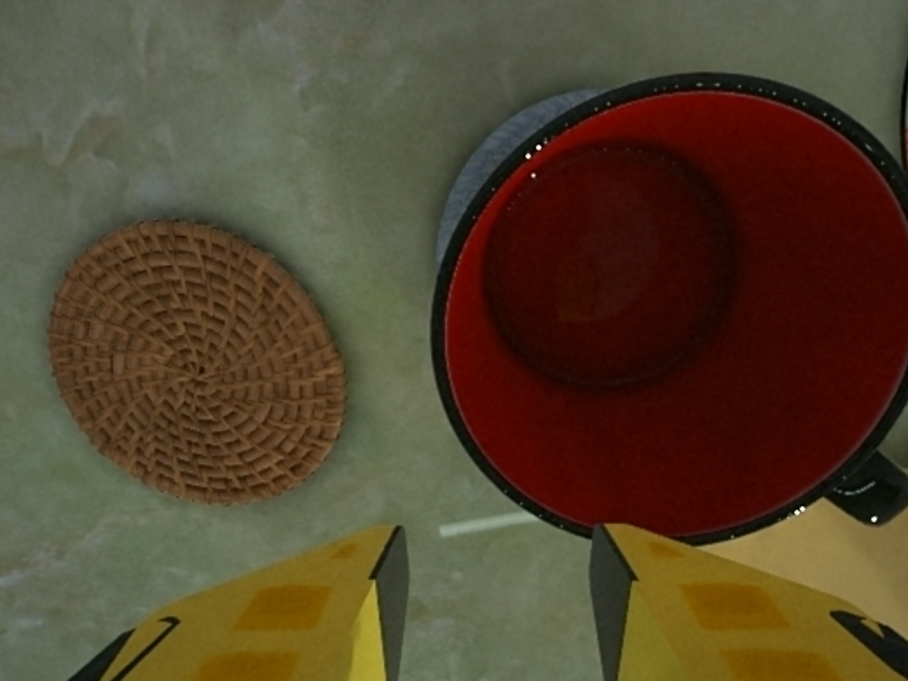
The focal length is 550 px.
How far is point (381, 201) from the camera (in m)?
0.182
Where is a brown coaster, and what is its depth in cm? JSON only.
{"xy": [159, 322], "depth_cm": 19.2}
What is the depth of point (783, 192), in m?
0.125
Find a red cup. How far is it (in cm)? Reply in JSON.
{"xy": [777, 254], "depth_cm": 14.2}
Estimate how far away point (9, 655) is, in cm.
25.9
